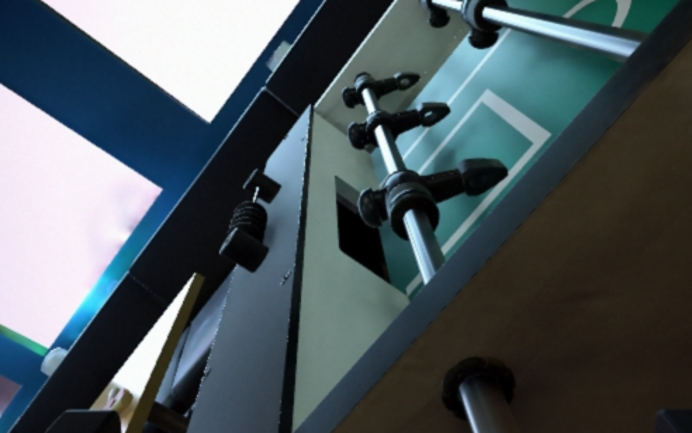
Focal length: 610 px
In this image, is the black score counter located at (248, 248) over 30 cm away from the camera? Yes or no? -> Yes.
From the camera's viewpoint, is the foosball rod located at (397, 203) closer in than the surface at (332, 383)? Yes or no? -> No.
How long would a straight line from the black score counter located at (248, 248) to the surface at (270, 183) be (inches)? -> My estimate is 6.7 in.
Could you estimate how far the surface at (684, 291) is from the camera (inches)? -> Looks like 8.7 in.
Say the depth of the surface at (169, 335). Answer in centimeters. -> Around 146.5 cm.
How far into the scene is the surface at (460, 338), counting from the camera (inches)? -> Estimated at 8.9 in.
